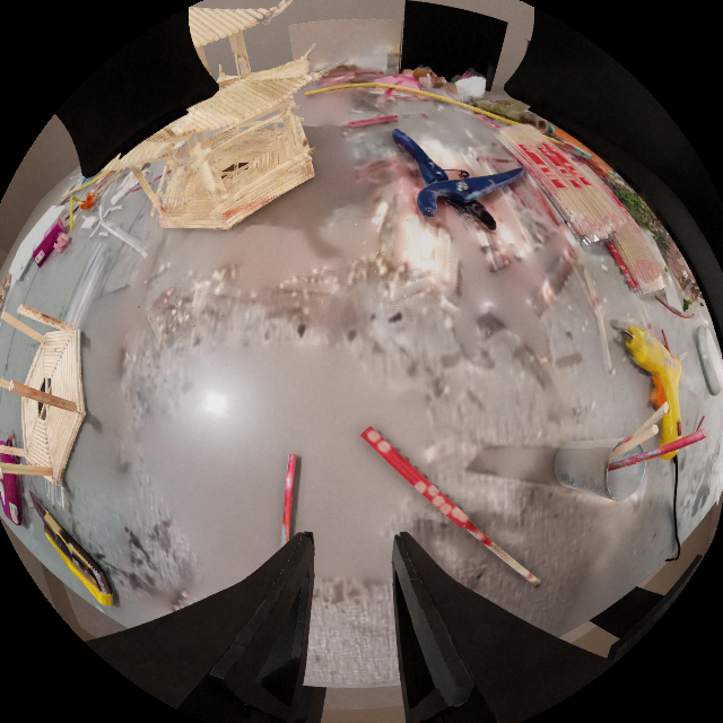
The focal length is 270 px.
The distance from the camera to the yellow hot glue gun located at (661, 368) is 14.5 centimeters.
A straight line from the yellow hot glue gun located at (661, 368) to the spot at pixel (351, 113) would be 50.8 centimeters long.
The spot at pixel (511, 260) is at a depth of 19.8 centimeters.
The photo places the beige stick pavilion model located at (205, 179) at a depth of 15.8 centimeters.
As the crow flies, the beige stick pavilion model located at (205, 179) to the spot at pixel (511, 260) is 26.3 centimeters.
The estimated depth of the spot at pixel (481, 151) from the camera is 25.7 centimeters.
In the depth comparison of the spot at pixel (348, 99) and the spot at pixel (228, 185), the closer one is the spot at pixel (228, 185).
